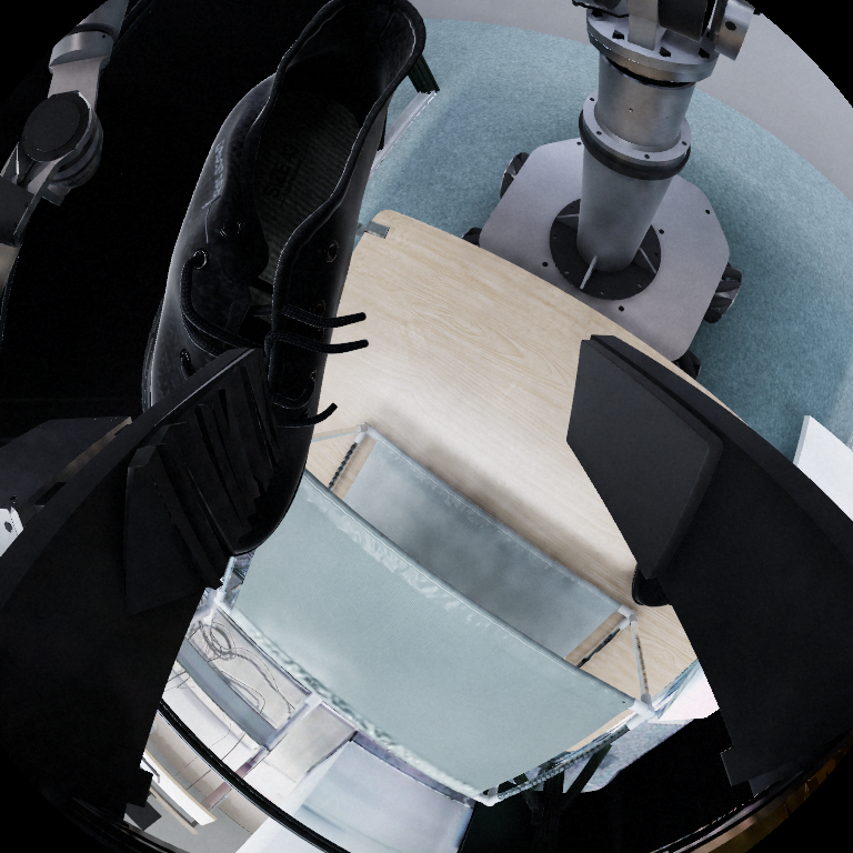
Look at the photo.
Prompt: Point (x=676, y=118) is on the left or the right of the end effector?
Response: right

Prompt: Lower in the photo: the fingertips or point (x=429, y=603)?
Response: point (x=429, y=603)

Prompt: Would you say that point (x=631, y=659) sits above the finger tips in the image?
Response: no

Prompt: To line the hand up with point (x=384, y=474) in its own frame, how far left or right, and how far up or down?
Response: left: 5.0 cm, down: 27.4 cm

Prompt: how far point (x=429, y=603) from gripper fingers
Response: 26.9 cm

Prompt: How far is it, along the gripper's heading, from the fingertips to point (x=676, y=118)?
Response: 25.6 cm

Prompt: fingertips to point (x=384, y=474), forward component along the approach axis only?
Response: 33.8 cm

